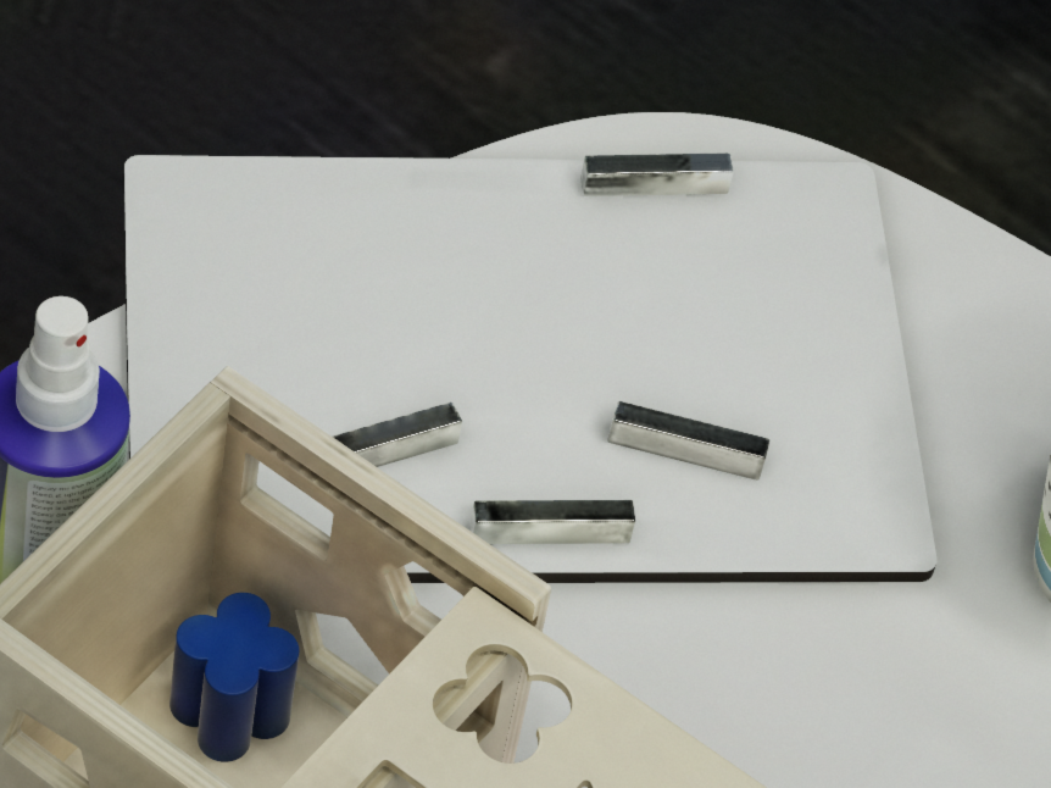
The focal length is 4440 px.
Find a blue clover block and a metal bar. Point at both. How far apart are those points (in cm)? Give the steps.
Blue clover block: pixel (209, 683), depth ≈ 155.7 cm
Metal bar: pixel (538, 526), depth ≈ 165.4 cm
Difference across the image ≈ 12.7 cm
Depth difference = 165.4 − 155.7 = 9.7 cm
Total distance = √(difference across the image² + depth difference²) = √(12.7² + 9.7²) = 16.0 cm
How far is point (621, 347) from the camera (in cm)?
172.8
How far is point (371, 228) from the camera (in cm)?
175.3
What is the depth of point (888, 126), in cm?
286.4
